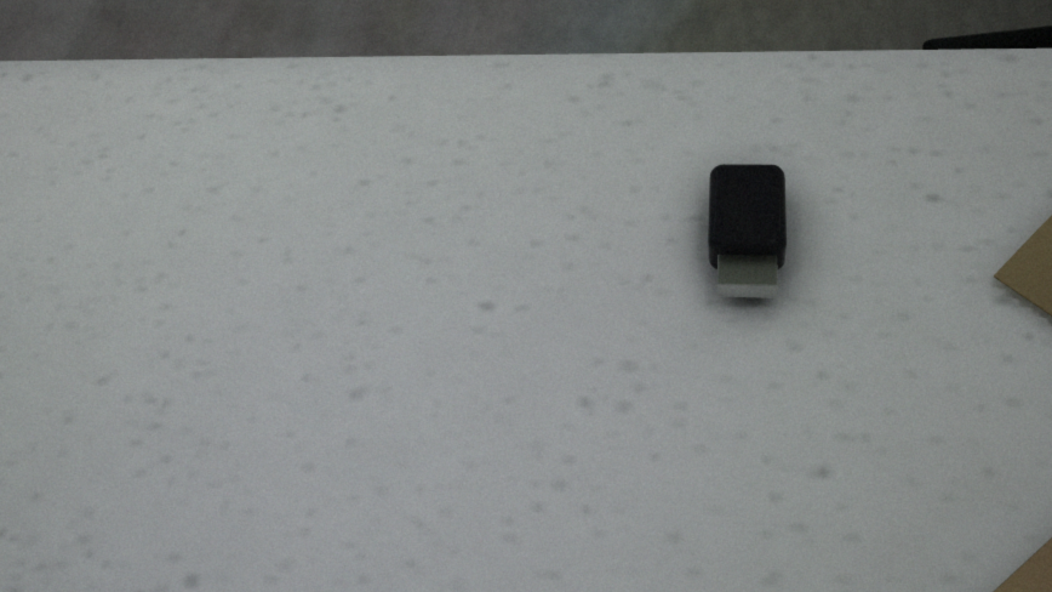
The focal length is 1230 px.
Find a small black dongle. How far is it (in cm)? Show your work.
Pixel: (756, 220)
Opposite edges: (707, 231), (786, 231)
Span in the image = 786 - 707 = 79 px
True span ≈ 1.6 cm
Depth = focal length * true span / span in the image = 1230 * 1.6 / 79 = 24.9 cm
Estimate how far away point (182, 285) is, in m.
0.286
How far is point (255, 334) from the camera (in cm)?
27.2
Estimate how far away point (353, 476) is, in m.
0.244
